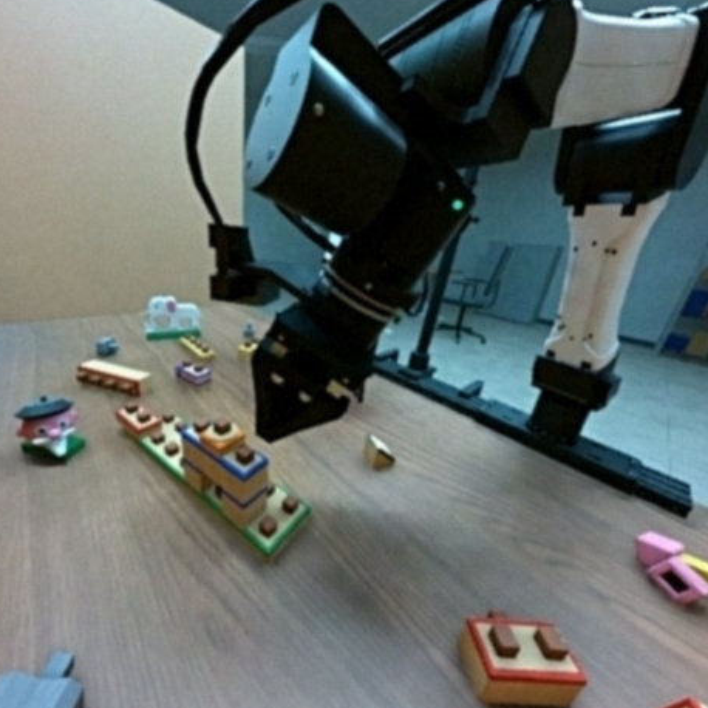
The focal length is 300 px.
> How far would I have to move to get from the spot at [565, 19] to the blue-rimmed block at pixel [240, 472] in a straight line?
12.9 inches
> depth from camera for the green-edged baseplate at pixel [280, 520]
11.3 inches
> Need depth of the red-edged brick at pixel [543, 668] from the camera.
8.6 inches
